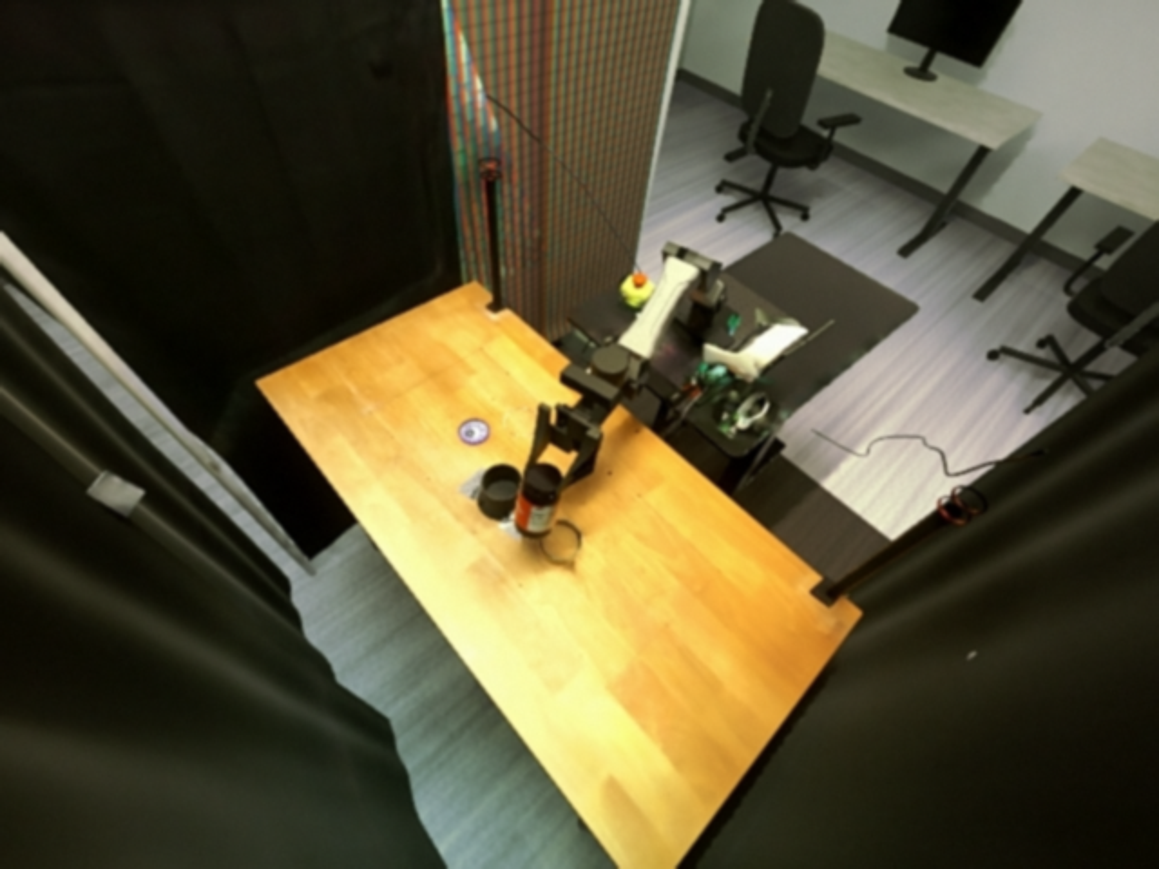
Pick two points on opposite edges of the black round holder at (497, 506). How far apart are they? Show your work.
Real size ≈ 11.0 cm
Edges: (492, 519), (505, 463)
Size in pixels = √((505 - 492)² + (519 - 463)²) = 57 px
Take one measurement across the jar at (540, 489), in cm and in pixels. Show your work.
Real size ≈ 13.5 cm
Edges: (531, 539), (546, 462)
Size in pixels = √((546 - 531)² + (539 - 462)²) = 78 px
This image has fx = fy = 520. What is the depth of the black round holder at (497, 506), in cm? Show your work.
Distance = focal length × real size / size in pixels = 520 × 11.0 / 57 = 100.4 cm
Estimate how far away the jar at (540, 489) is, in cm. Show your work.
Distance = focal length × real size / size in pixels = 520 × 13.5 / 78 = 90.0 cm
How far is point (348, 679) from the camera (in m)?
1.590
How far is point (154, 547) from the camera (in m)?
0.529
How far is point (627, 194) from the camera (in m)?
2.055
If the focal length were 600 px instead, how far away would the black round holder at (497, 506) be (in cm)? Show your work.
Distance = focal length × real size / size in pixels = 600 × 11.0 / 57 = 115.8 cm
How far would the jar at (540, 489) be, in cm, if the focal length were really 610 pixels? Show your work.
Distance = focal length × real size / size in pixels = 610 × 13.5 / 78 = 105.6 cm
